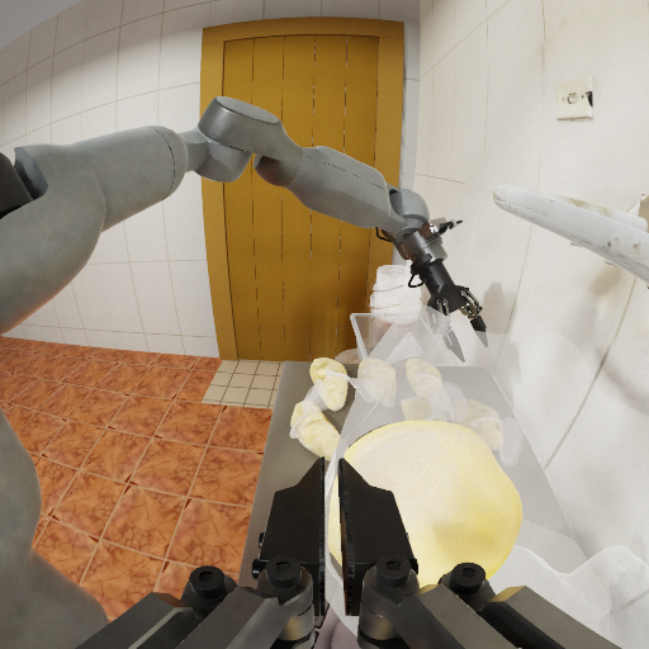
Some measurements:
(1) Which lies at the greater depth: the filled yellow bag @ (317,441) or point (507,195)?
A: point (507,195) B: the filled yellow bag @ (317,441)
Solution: B
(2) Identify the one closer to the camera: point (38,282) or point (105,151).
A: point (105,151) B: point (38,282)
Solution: B
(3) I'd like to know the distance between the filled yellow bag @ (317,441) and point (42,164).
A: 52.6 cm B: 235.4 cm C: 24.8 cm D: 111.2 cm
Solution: A
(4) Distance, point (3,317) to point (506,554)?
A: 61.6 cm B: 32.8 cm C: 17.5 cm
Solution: B
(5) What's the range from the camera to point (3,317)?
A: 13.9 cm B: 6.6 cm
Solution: A
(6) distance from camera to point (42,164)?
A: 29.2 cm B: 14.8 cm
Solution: B
